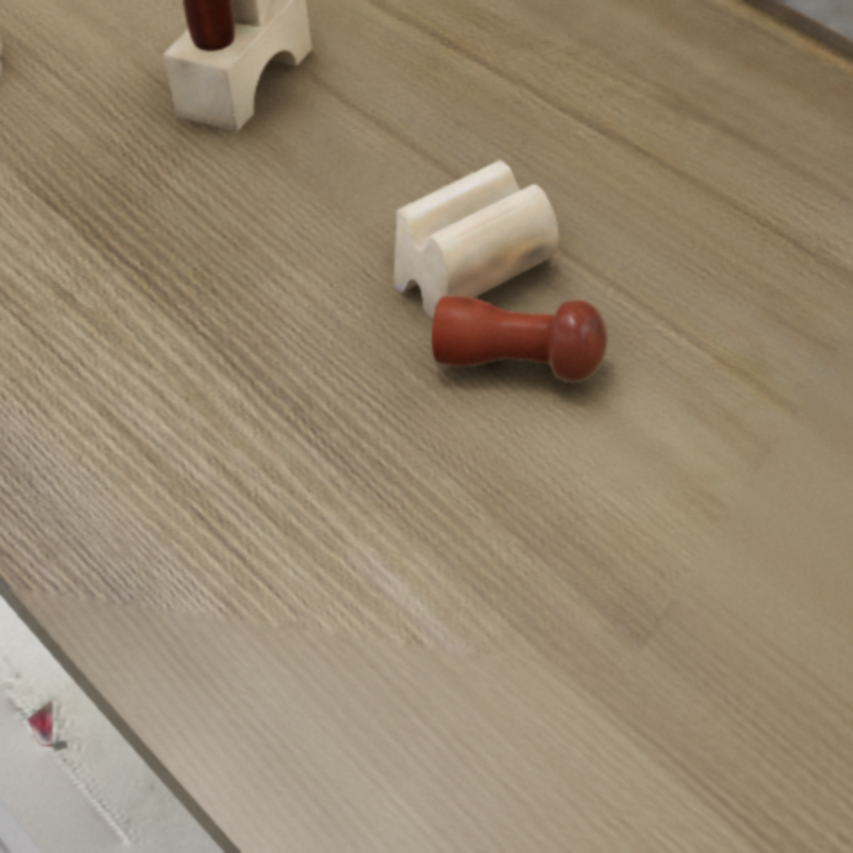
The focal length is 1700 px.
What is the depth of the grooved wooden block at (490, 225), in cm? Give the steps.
Actual size ≈ 6.1 cm
Edge pixels: (394, 274), (547, 198)
Size in pixels = √((547 − 394)² + (274 − 198)²) = 171 px
Distance = focal length × actual size ÷ size in pixels = 1700 × 6.1 ÷ 171 = 60.6 cm
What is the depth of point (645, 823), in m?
0.463
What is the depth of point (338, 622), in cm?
51.3
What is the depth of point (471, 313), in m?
0.572
